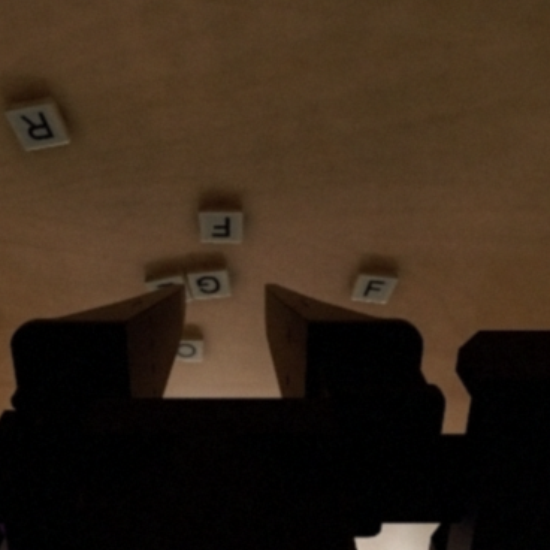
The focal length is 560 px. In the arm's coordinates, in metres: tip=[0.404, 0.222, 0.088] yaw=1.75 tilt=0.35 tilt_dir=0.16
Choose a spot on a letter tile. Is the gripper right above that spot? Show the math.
Letter tile: at (214, 217)
Going straight down, the gripper lands at: (227, 228)
Error right in the picture ≈ -0.006 m
Error up in the picture ≈ 0.006 m
Picture right, in the arm's axes = (cos(yaw), sin(yaw)) = (cos(1.75), sin(1.75)) = (-0.178, 0.984)
Picture up, in the arm's axes = (-sin(yaw), cos(yaw)) = (-0.984, -0.178)
Move = error right × picture right + error up × picture up = -0.006 × (-0.178, 0.984) + 0.006 × (-0.984, -0.178) = (-0.005, -0.007) m
Goal = tip + move = (0.404, 0.222) + (-0.005, -0.007) = (0.399, 0.215) m
Length of the move = √((-0.005)² + (-0.007)²) = 0.009 m
Lined up (within 0.02 m)? 0.009 < 0.02, so yes
